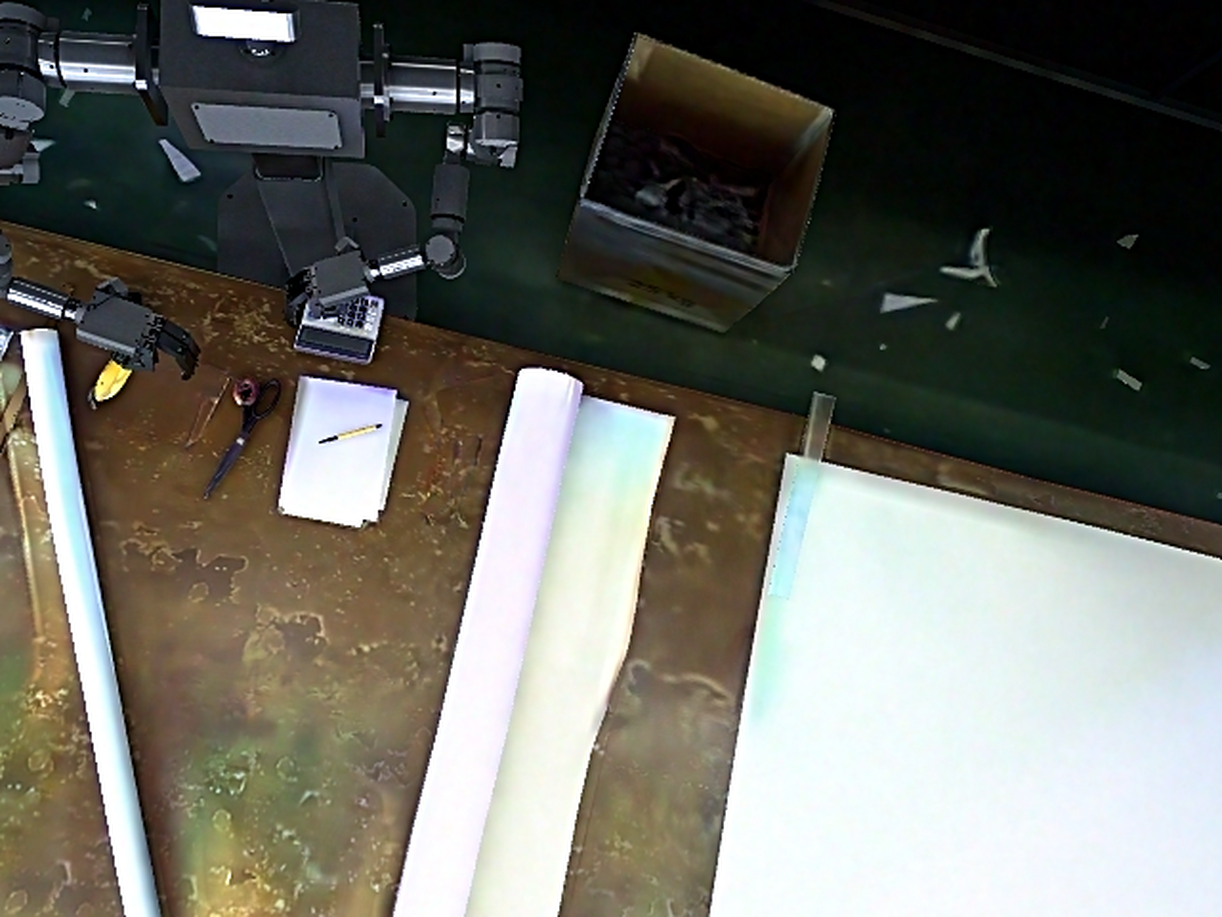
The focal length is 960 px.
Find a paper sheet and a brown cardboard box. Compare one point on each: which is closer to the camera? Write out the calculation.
Paper sheet: at (317, 488), depth ~ 206.2 cm
Brown cardboard box: at (728, 106), depth ~ 284.0 cm
Compare the depths: 206.2 < 284.0
Closer to the camera: paper sheet
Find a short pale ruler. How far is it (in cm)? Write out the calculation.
Position in the image: (818, 400)
Edge pixels: (778, 595), (824, 394)
Apparent size = sqrt((824 - 778)**2 + (595 - 394)**2) = 206 px
Physical size ~ 49.9 cm
Distance from the camera = focal length * physical size / apparent size = 960 * 49.9 / 206 = 232.5 cm
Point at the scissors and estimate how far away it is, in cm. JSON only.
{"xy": [254, 398], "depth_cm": 205.3}
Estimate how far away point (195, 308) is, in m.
2.07
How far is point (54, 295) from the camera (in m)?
1.75
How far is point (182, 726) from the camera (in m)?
1.95
